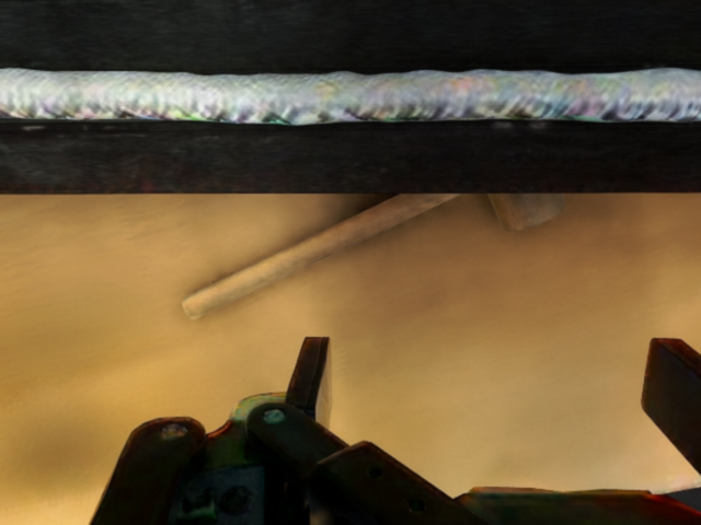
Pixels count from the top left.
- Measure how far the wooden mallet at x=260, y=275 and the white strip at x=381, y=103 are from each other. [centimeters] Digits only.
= 10.6
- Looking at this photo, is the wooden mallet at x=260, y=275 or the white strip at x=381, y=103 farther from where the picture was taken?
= wooden mallet
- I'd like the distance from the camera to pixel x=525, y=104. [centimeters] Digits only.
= 18.7
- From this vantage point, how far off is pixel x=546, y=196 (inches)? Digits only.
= 9.2
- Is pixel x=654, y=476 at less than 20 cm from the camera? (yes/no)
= no
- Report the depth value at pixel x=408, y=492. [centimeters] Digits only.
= 8.3
